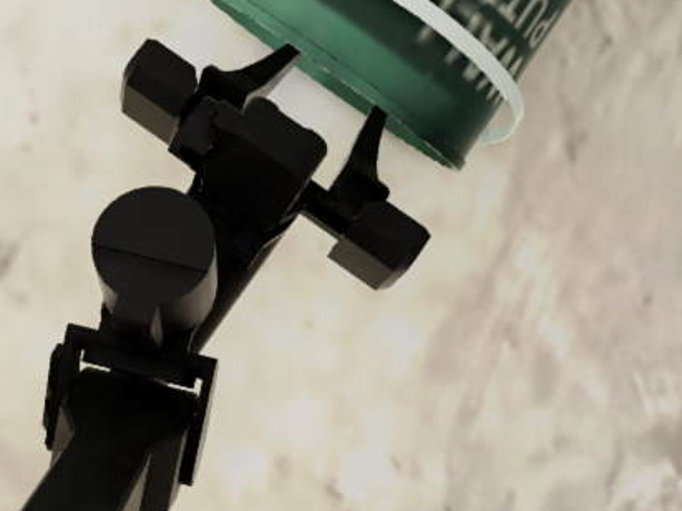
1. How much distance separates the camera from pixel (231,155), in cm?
About 64.6 cm.
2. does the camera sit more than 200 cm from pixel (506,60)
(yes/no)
No.
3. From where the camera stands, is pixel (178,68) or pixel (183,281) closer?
Pixel (183,281).
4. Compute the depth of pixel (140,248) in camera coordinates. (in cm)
About 59.5 cm.
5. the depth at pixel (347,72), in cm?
About 64.5 cm.
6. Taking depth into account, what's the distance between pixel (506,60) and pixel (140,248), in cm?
About 22.3 cm.
